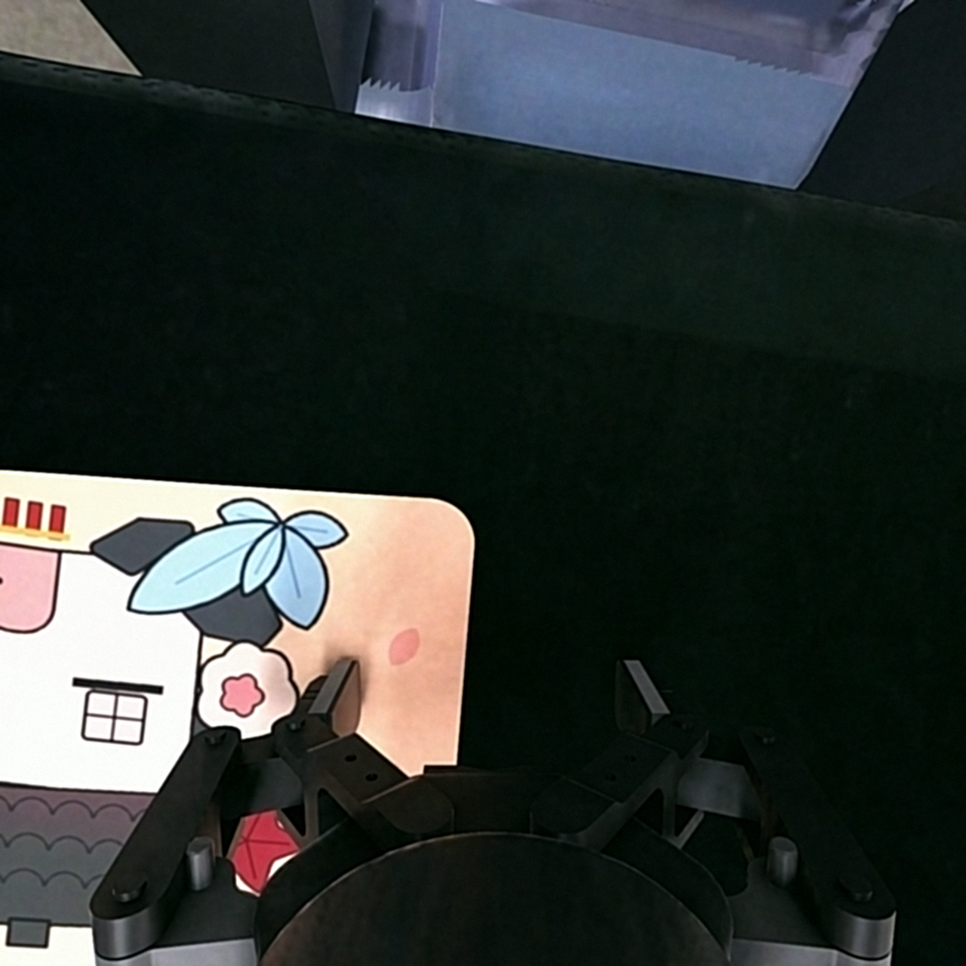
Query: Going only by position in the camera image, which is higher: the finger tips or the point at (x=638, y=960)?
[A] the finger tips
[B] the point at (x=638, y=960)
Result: [A] the finger tips
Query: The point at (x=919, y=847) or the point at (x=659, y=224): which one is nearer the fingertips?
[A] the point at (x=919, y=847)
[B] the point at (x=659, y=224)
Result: [B] the point at (x=659, y=224)
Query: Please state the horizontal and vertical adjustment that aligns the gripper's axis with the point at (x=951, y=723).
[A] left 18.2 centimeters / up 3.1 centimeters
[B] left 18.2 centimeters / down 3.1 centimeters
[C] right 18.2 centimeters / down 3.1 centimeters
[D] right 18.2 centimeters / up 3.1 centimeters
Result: [C] right 18.2 centimeters / down 3.1 centimeters
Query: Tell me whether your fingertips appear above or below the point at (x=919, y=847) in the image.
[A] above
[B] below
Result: [A] above
